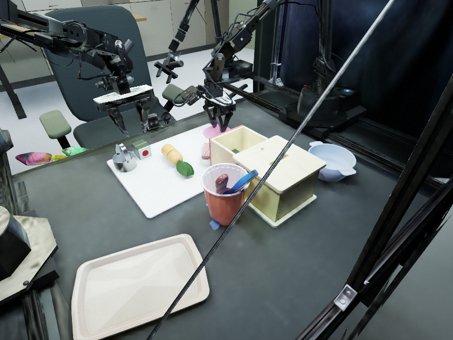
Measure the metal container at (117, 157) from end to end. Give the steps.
Physical size ~ 7.9 cm
Endpoints: (119, 143), (128, 171)
Size in the image = sqrt((128 - 119)**2 + (171 - 143)**2) = 29 px
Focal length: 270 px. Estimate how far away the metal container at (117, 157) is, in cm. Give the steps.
Distance from the camera = focal length * physical size / size in the image = 270 * 7.9 / 29 = 73.6 cm
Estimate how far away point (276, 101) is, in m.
1.108
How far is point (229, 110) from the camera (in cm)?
81.4
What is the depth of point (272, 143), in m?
0.655
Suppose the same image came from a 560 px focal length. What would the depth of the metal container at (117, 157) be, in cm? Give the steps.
Distance from the camera = focal length * physical size / size in the image = 560 * 7.9 / 29 = 152.6 cm
